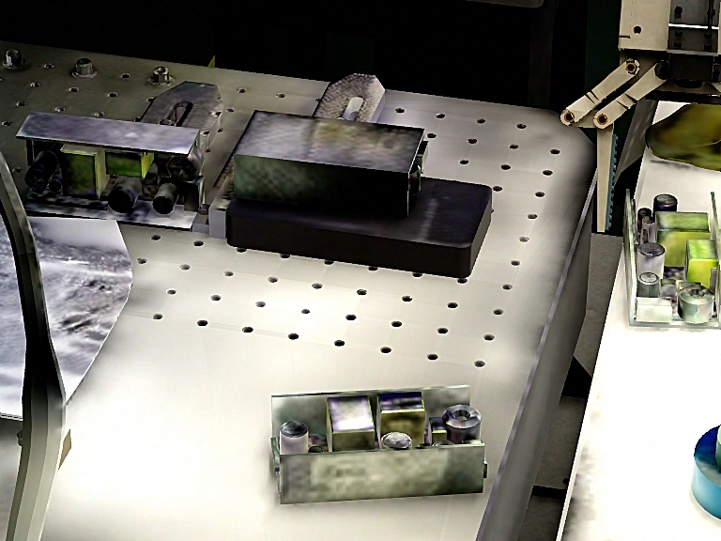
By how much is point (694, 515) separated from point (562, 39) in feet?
4.976

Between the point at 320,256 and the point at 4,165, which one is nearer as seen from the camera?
the point at 4,165

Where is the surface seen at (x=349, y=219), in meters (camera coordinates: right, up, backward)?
(-0.006, 0.029, -1.413)

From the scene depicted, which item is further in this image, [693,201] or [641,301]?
[693,201]

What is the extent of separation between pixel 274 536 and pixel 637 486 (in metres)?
0.195

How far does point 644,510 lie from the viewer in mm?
1262

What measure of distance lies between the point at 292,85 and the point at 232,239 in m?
0.191

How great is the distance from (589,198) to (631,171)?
0.094m

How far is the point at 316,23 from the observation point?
2453 mm

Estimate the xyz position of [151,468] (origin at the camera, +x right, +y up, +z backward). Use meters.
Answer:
(-0.103, -0.098, -1.253)

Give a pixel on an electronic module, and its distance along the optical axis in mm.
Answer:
[679,294], 1392 mm

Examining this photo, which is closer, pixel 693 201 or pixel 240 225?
pixel 240 225

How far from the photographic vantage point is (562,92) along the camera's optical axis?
276.7cm

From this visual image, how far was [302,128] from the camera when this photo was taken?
143.9 centimetres

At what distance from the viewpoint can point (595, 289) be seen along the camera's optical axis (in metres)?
2.255

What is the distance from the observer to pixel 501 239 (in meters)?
1.435

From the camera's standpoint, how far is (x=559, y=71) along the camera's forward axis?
2.753 m

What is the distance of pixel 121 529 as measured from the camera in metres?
1.212
